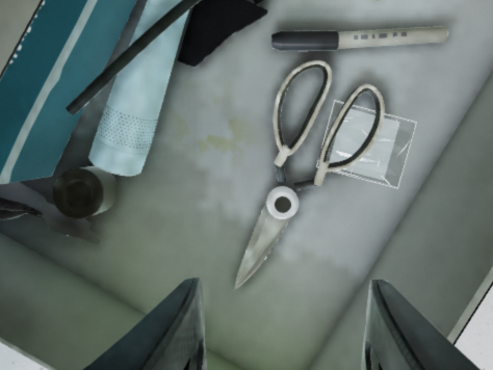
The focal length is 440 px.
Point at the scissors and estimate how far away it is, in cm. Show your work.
Location: (259, 248)
Endpoints: (252, 274), (288, 188)
Apparent size = √((288 − 252)² + (274 − 188)²) = 93 px
Actual size ≈ 7.1 cm
Depth = focal length × actual size / apparent size = 440 × 7.1 / 93 = 33.6 cm
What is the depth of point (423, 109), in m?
0.334
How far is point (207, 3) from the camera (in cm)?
31.9
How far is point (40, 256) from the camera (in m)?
0.334
